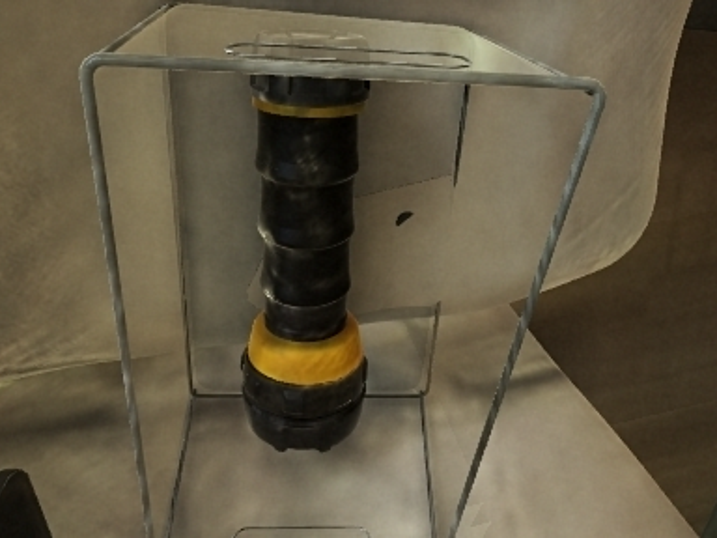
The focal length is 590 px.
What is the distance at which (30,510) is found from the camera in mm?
71

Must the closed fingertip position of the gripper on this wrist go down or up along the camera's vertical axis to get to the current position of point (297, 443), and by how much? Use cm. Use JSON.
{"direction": "down", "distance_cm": 6.5}

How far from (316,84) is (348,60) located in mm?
71

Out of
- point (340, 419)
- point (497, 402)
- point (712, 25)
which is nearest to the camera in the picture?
point (497, 402)

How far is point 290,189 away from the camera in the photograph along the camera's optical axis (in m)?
0.251

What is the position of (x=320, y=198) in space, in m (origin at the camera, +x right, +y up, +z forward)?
(-0.017, 0.030, 0.255)

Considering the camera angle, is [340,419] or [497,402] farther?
[340,419]

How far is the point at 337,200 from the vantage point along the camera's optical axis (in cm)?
26.0

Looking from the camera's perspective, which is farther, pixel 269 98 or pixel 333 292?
pixel 333 292

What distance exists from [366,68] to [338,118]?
0.092 metres

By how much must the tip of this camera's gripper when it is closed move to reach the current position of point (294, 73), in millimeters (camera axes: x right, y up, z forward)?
(-20, 74, 62)

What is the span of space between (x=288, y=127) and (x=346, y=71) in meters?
0.092

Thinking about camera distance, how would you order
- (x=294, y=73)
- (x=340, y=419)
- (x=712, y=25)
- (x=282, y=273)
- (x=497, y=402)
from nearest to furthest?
(x=294, y=73) < (x=497, y=402) < (x=282, y=273) < (x=340, y=419) < (x=712, y=25)

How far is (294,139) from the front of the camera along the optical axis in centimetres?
24.1

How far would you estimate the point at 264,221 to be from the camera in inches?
10.50

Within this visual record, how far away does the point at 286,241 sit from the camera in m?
0.261

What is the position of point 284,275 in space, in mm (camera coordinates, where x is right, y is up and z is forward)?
(-34, -3, 271)

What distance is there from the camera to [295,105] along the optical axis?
231 mm

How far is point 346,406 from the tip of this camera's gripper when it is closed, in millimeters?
219

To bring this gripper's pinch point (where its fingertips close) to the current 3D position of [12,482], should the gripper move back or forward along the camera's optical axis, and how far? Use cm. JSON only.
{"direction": "back", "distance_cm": 2.1}

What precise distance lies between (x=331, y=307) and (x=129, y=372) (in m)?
0.108

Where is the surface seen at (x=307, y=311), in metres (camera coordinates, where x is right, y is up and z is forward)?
(-0.024, -0.020, 0.279)

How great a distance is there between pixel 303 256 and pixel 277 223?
0.063 ft

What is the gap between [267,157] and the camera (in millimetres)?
250

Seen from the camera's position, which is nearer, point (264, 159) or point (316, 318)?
point (264, 159)

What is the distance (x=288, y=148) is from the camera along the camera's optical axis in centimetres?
24.3

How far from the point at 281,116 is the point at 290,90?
0.012 metres
